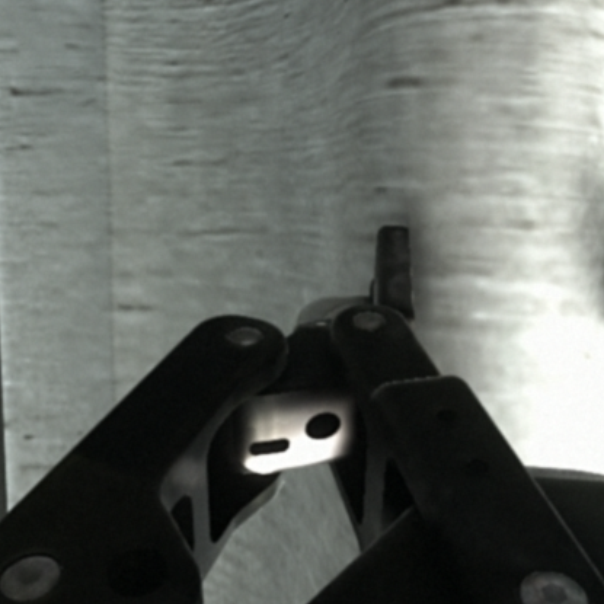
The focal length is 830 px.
[request] Going by depth from the camera, is pixel [294, 571] the nearer one relative to pixel [415, 547]?
[reply] No
[request] What's the camera's distance to pixel [459, 513], in centimeters? Answer in a sentence.
[reply] By my estimate, pixel [459, 513] is 8.3 cm from the camera.
[request] What's the z-distance of pixel [539, 85] from the camera, in centimeters? Answer in a sentence.
[reply] Relative to the camera, pixel [539, 85] sits at a depth of 14.8 cm.
[request] How much depth separates pixel [533, 504] from pixel [483, 211], in centimeters? Answer in a sentence.
[reply] The depth offset of pixel [483, 211] relative to pixel [533, 504] is 6.9 cm.
[request] Measure how far pixel [459, 513] and pixel [211, 69] are from each other. (Unit: centimeters) Answer in a sentence.
[reply] The real-world distance between pixel [459, 513] and pixel [211, 69] is approximately 20.3 cm.
[request] What is the distance between pixel [533, 504] and pixel [483, 211], measured point to point, in centimeters? Answer in a sentence.
[reply] The estimated distance from pixel [483, 211] to pixel [533, 504] is 7.9 cm.
[request] Is pixel [211, 69] at less than 50 cm from the camera?
[reply] Yes
